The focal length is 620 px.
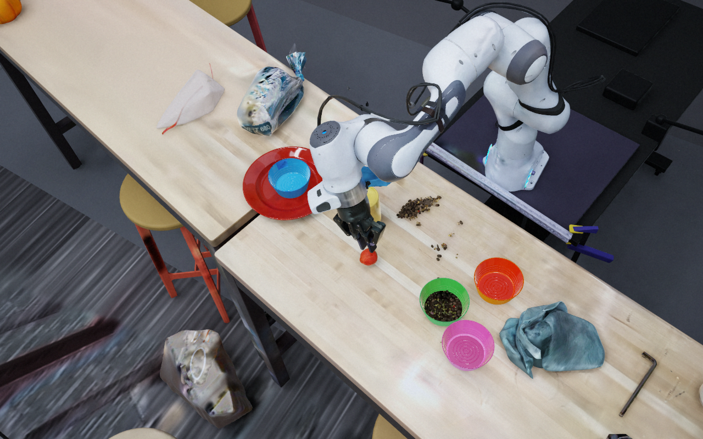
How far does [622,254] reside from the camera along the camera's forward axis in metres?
2.65

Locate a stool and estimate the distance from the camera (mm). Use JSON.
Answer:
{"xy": [137, 196], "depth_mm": 2079}

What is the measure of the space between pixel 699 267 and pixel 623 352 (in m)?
1.44

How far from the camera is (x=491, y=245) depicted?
5.268 ft

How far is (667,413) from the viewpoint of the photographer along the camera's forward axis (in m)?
1.34

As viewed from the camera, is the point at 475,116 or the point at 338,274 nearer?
the point at 338,274

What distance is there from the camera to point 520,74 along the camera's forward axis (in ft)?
4.42

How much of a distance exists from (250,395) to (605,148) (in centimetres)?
156.6

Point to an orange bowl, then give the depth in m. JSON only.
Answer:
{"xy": [500, 272], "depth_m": 1.554}

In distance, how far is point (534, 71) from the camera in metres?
1.35

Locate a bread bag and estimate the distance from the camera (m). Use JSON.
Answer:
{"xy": [275, 90], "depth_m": 1.828}

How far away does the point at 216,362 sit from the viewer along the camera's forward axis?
7.515ft

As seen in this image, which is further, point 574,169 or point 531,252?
point 574,169

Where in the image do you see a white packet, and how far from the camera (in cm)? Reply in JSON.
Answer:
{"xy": [199, 91], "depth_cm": 190.0}

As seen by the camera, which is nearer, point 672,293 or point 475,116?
point 475,116

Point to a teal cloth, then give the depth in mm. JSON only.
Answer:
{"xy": [541, 341], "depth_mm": 1371}

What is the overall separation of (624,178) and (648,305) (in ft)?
2.63

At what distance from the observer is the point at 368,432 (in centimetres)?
228.6

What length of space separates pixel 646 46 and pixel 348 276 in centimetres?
152.3

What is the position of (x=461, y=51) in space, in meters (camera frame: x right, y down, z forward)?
(0.226, -0.347, 1.272)

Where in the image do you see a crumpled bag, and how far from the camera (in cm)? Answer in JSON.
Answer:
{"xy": [216, 387], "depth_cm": 222.9}

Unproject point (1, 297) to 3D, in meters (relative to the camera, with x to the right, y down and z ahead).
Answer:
(-1.517, 0.337, 2.682)

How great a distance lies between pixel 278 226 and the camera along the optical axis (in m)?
1.68
